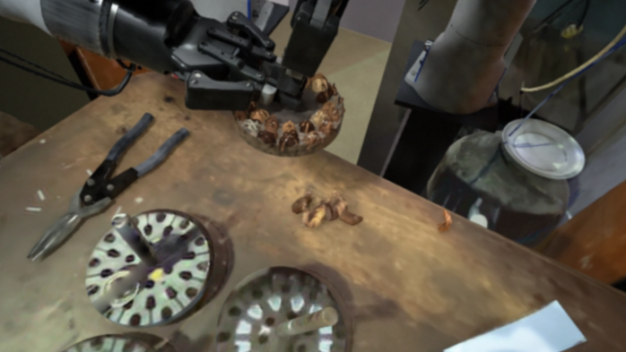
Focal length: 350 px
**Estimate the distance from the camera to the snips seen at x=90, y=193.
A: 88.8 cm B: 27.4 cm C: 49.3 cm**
C

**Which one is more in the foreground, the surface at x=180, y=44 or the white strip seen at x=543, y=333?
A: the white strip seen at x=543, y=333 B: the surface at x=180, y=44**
B

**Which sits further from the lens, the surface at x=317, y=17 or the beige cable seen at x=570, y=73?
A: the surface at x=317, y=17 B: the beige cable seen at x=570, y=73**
B

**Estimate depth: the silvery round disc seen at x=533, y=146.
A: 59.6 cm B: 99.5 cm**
B

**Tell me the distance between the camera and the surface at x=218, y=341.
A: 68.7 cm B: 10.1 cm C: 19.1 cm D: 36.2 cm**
D

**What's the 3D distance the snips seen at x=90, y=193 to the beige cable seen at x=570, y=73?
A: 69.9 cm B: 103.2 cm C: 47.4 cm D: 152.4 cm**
B

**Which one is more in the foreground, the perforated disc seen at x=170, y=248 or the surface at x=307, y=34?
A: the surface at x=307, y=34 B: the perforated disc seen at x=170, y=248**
A

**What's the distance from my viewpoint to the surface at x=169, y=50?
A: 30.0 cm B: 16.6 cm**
A

